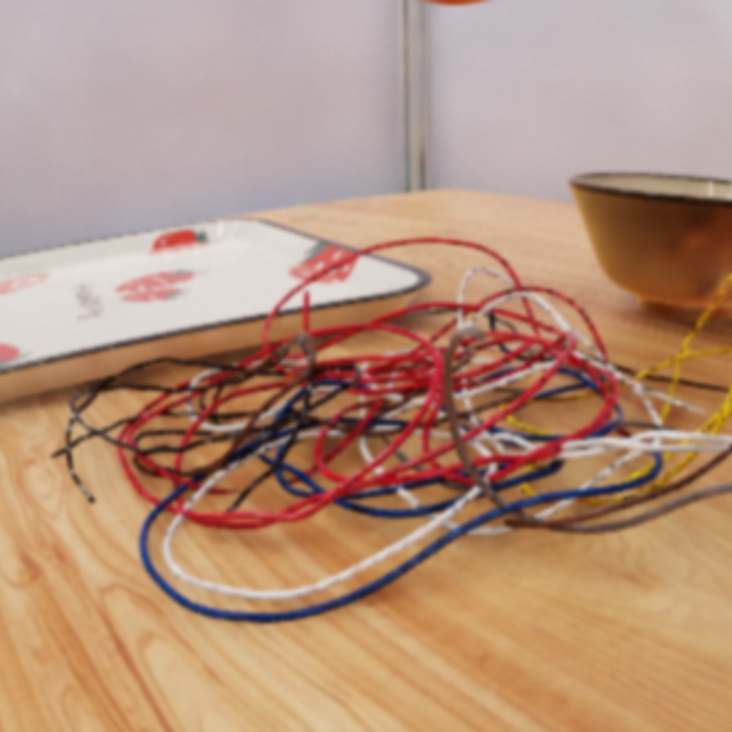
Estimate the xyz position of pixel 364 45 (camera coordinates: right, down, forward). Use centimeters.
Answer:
(-1.1, -41.1, 95.2)

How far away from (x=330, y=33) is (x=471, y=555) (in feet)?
2.869

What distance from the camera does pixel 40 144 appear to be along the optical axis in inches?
30.07

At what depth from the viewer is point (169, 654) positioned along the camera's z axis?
152 millimetres

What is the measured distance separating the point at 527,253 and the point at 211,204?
1.547ft

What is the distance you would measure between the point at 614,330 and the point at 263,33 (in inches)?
27.01

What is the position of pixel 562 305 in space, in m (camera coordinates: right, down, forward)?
(0.102, -0.033, 0.400)

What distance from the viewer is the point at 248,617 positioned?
0.524 feet

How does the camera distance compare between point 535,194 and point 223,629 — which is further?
point 535,194

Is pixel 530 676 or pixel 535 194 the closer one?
pixel 530 676

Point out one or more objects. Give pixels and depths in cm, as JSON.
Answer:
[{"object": "long white cable", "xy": [671, 448], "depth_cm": 17.1}, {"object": "red cable", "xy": [295, 513], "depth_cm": 18.6}]

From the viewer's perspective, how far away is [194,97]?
2.783 feet

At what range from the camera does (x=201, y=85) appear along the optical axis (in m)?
0.849

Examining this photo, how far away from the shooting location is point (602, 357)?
11.57 inches

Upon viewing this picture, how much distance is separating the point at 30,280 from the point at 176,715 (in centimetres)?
49.3

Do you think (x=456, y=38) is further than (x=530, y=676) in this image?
Yes

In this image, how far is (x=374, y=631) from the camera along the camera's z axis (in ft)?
0.510

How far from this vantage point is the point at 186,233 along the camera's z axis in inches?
25.57
